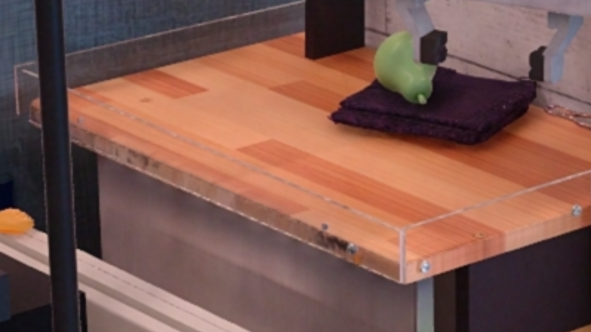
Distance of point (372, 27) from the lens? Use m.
1.90

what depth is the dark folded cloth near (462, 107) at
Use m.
1.74

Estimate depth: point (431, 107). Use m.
1.74

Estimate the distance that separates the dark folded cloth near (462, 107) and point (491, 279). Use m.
0.19

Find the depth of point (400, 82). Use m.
1.74

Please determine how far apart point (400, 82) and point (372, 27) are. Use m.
0.17

